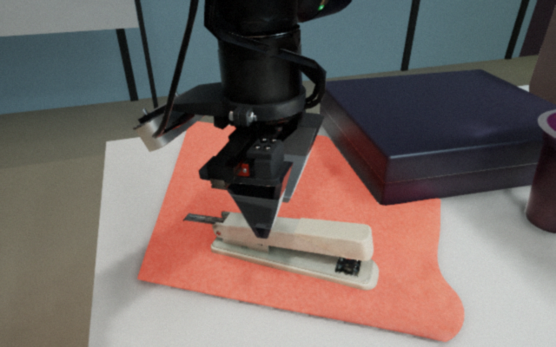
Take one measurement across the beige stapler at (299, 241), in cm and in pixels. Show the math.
True span ≈ 18.7 cm
Edge pixels: (188, 214), (370, 258)
Apparent span = √((370 - 188)² + (258 - 214)²) = 187 px
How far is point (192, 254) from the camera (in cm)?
39.4
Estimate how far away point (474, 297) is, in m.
0.36
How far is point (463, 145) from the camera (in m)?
0.45
